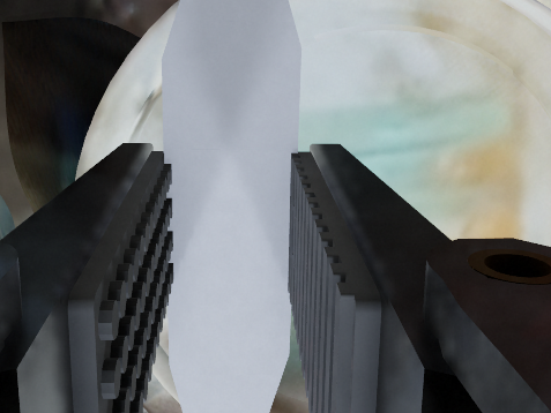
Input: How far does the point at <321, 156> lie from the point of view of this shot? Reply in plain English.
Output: Around 10 centimetres.
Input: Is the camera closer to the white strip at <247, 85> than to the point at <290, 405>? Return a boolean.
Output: True
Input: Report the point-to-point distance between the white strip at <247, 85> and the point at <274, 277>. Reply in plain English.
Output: Looks like 3 centimetres.
